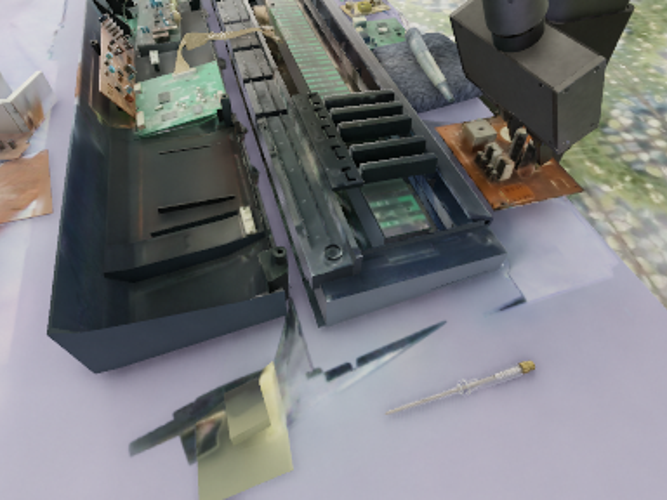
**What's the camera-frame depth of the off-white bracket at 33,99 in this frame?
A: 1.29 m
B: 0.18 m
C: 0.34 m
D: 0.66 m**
D

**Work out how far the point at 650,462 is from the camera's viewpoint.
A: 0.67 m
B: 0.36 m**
B

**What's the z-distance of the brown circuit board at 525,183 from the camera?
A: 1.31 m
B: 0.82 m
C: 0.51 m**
C

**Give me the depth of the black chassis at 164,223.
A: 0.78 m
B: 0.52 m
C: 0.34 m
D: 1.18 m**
B

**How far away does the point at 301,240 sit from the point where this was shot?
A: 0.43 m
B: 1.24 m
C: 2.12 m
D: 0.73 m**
A

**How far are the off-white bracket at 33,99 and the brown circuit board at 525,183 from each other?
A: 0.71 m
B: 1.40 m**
A

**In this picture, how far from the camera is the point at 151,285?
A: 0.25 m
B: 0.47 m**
B

